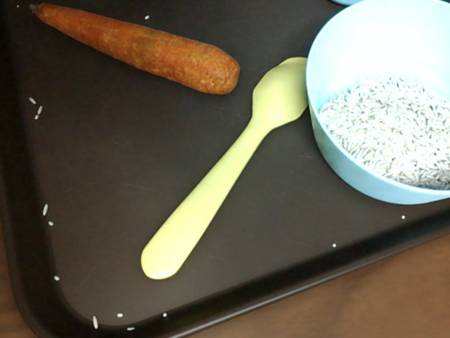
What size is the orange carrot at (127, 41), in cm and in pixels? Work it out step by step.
Actual span ≈ 13.3 cm
Edges: (32, 10), (238, 79)
Span in pixels = √((238 - 32)² + (79 - 10)²) = 217 px
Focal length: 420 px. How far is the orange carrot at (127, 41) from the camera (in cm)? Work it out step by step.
Distance = focal length · actual span / span in pixels = 420 · 13.3 / 217 = 25.7 cm
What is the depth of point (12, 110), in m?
0.237
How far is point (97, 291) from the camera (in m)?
0.207
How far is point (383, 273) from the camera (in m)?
0.224
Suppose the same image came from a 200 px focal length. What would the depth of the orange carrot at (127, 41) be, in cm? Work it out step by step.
Distance = focal length · actual span / span in pixels = 200 · 13.3 / 217 = 12.3 cm
